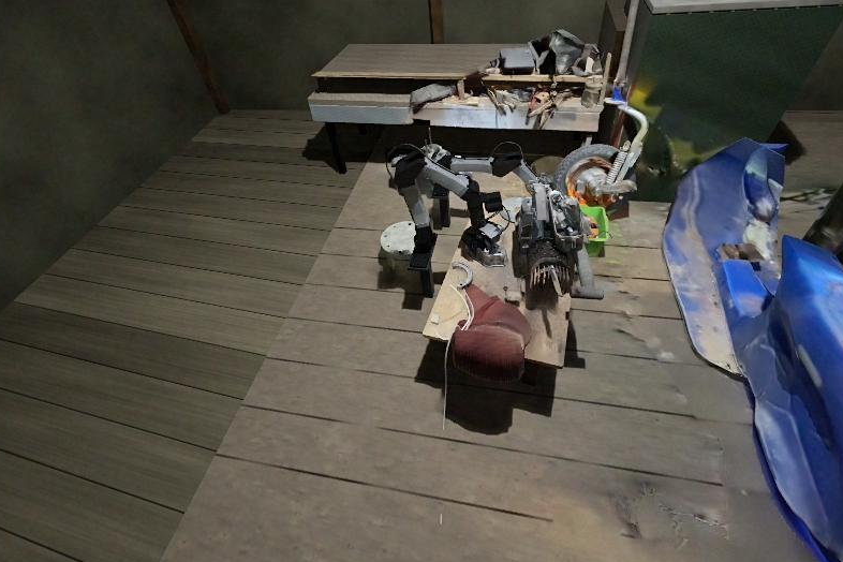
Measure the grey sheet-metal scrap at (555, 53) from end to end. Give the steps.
Physical size ≈ 22.6 cm
Edge pixels: (536, 60), (584, 43)
Size in the image = √((584 − 536)² + (60 − 43)²) = 51 px
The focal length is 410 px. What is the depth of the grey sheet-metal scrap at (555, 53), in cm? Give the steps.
Distance = focal length × physical size / size in the image = 410 × 22.6 / 51 = 181.7 cm
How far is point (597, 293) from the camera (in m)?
1.263
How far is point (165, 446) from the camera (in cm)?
147.9
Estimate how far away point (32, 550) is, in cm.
128.8
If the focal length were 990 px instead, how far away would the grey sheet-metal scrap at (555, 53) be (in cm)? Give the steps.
Distance = focal length × physical size / size in the image = 990 × 22.6 / 51 = 438.7 cm
